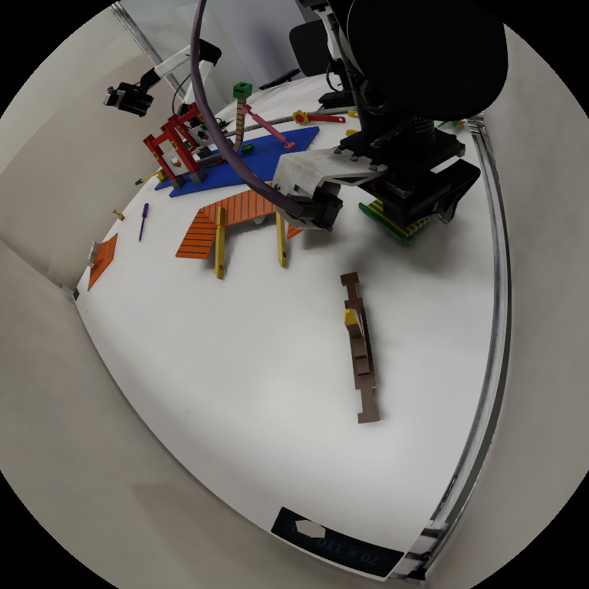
Operator: Is it the point at <281, 190> or the green block @ <241, 92> that's closer to the camera?
Robot: point at <281, 190>
Operator: Is it the roof @ <202, 227> or the point at <491, 427> that's closer to the camera?
Robot: point at <491, 427>
Operator: Is it the point at <320, 156> or the point at <145, 320> that's closer to the camera?
Robot: point at <320, 156>
Operator: More than 5.2 cm between the camera and the point at <371, 541>?
Robot: yes
Operator: Need depth of the point at <303, 399> from the camera. (Unit: centimeters) Number only.
Robot: 19.7
